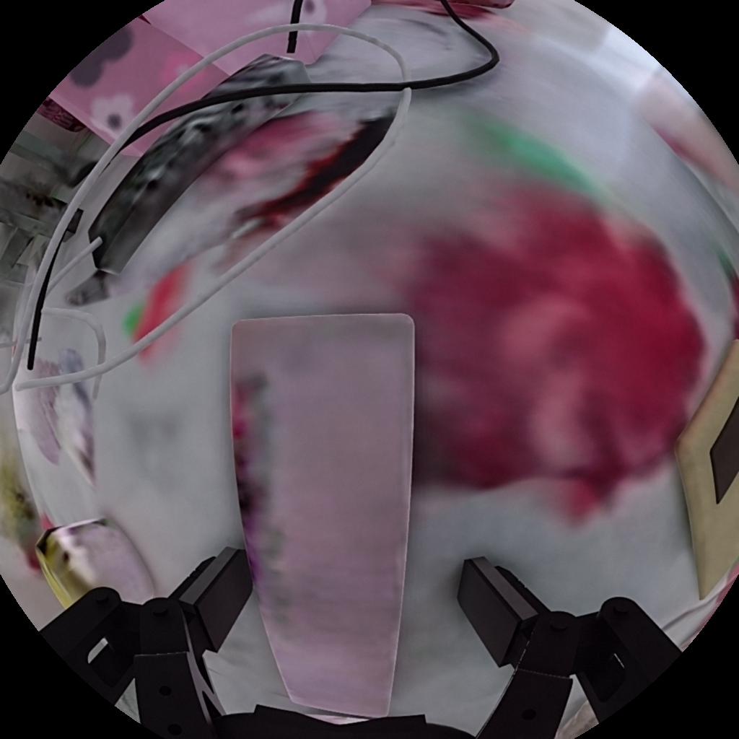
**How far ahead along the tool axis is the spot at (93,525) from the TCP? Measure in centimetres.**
0.6 cm

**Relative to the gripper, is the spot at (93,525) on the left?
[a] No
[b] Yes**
b

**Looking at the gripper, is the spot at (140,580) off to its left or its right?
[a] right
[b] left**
b

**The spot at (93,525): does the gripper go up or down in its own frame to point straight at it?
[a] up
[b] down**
b

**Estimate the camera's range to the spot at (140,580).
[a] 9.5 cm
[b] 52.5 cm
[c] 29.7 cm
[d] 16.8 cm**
a

